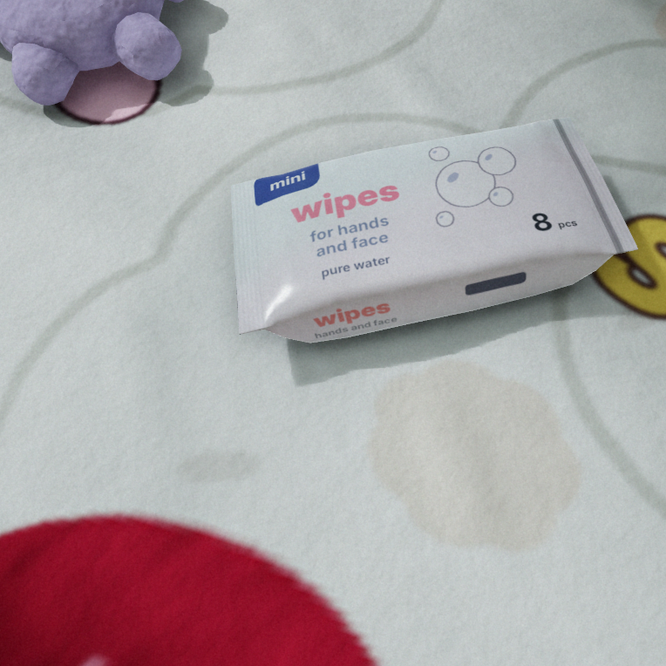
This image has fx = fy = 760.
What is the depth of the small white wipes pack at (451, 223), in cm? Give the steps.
Physical size ≈ 8.9 cm
Edges: (235, 270), (609, 190)
Size in the image = sqrt((609 - 235)^2 + (270 - 190)^2) = 382 px
Distance from the camera = focal length * physical size / size in the image = 760 * 8.9 / 382 = 17.7 cm
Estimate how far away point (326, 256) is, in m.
0.169
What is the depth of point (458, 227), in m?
0.172
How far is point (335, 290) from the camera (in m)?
0.165
